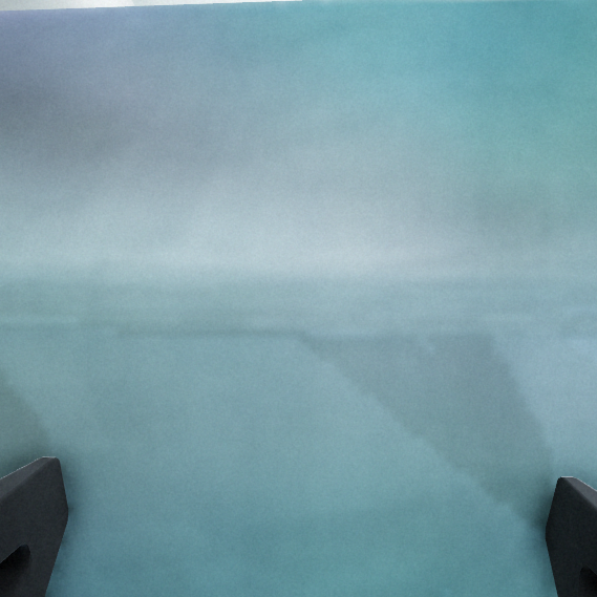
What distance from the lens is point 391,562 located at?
0.118m

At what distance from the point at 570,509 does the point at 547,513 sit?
1.1 cm

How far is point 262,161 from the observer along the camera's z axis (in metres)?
0.123

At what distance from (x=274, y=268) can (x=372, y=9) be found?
7.7cm

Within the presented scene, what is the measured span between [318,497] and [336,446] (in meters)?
0.011

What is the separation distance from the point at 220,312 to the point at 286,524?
0.135 feet

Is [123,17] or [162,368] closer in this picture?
[162,368]

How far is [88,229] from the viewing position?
0.115 meters

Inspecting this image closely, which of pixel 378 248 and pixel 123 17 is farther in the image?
pixel 123 17

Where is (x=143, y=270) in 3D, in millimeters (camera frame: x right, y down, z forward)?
(-27, -5, 111)

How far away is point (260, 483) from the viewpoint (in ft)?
0.378

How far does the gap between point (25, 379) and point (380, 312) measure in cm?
6.3

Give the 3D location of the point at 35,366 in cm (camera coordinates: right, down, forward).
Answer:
(-4.6, 1.2, 11.2)

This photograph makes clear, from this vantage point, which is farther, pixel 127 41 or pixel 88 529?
pixel 127 41

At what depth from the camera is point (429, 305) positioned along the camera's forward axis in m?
0.108

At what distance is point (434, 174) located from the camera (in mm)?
120

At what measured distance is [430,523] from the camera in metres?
0.116

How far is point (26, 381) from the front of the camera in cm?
11.3

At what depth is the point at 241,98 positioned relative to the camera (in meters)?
0.133

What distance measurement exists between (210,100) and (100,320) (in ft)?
0.174

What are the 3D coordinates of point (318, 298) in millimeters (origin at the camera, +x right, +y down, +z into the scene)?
(3, 0, 109)
